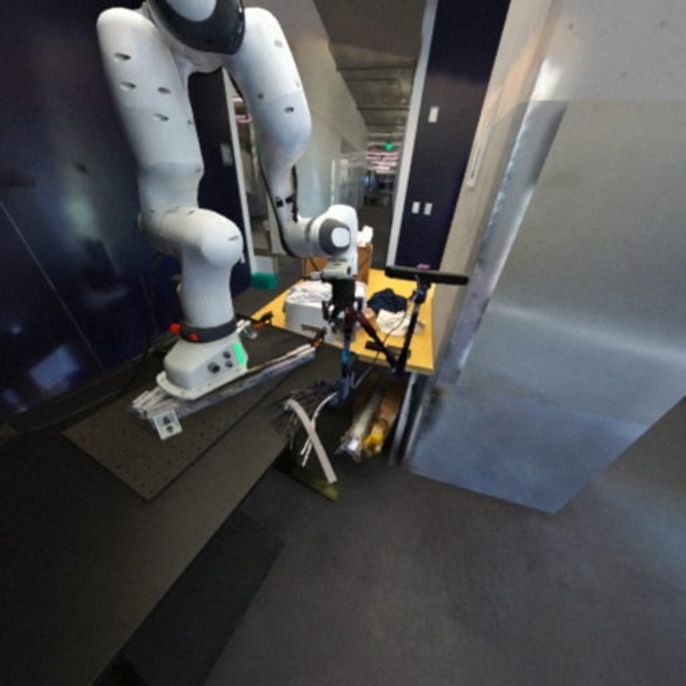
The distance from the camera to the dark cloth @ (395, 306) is one hundred twenty-eight centimetres.
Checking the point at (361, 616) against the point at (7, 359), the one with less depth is the point at (361, 616).
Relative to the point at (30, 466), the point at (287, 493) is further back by seventy-eight centimetres.
